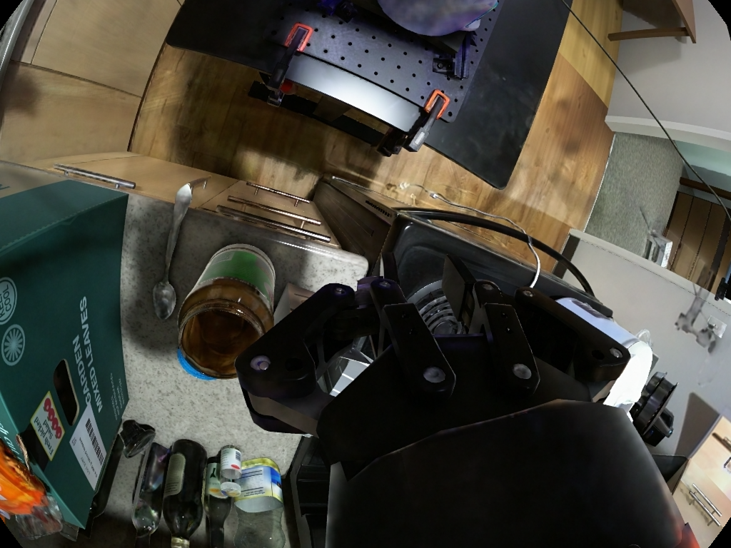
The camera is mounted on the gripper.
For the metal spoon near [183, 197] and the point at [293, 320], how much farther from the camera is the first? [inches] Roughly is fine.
10 inches.
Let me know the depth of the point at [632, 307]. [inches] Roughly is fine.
48 inches.
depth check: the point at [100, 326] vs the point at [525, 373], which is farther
The point at [100, 326].
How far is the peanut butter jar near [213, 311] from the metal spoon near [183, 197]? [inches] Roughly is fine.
6 inches.
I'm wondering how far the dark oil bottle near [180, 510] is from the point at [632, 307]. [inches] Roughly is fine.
80 inches.
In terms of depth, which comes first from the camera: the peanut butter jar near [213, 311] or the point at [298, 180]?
The peanut butter jar near [213, 311].
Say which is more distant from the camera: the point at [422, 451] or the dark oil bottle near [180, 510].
The dark oil bottle near [180, 510].
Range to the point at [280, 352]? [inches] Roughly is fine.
3 inches.
